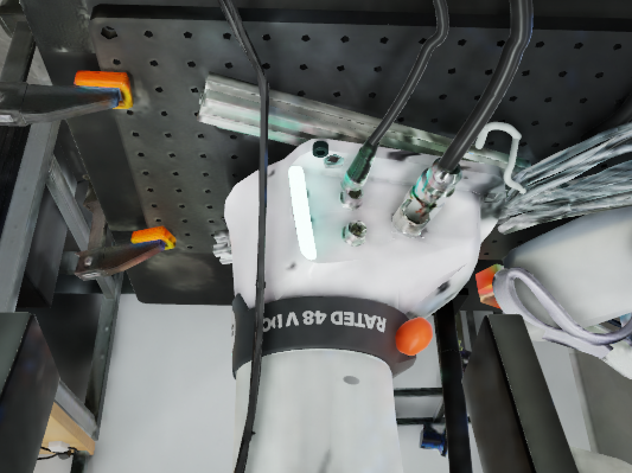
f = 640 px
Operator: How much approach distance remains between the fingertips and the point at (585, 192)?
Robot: 30.5 cm
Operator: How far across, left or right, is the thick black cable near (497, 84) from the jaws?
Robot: 13.1 cm to the right
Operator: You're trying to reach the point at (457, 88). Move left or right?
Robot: right
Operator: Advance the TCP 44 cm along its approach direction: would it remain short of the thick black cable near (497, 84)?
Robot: no
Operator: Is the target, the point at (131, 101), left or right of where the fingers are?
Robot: left
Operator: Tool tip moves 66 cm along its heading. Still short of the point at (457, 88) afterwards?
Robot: no
